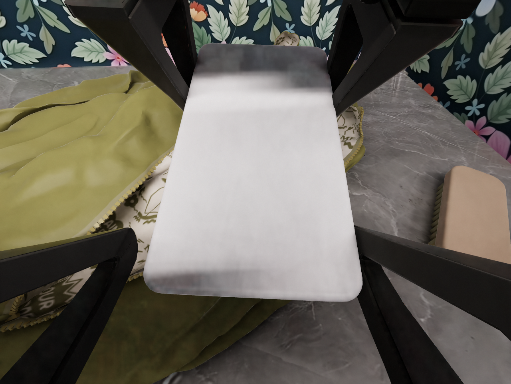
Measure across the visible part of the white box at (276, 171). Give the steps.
Real span ≈ 7.8 cm
Endpoints: (169, 167), (345, 175)
Span in the image = √((345 - 169)² + (175 - 167)²) = 176 px
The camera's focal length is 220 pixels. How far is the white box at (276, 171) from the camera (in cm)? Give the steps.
Depth = focal length · real span / span in the image = 220 · 7.8 / 176 = 9.8 cm
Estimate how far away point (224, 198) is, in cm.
9.1
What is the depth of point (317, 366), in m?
0.180
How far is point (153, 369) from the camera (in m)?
0.160
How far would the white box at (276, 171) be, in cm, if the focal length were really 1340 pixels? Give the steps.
Depth = focal length · real span / span in the image = 1340 · 7.8 / 176 = 59.4 cm
